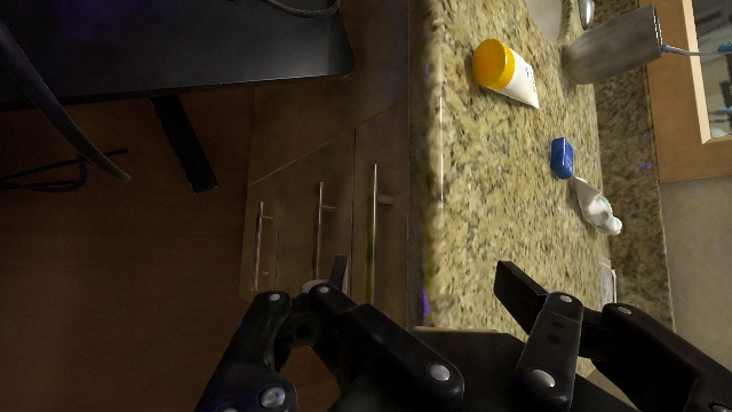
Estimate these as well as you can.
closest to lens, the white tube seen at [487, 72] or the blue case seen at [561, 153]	white tube
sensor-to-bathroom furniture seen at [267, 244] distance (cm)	63.3
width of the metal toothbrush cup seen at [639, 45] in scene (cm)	8.4
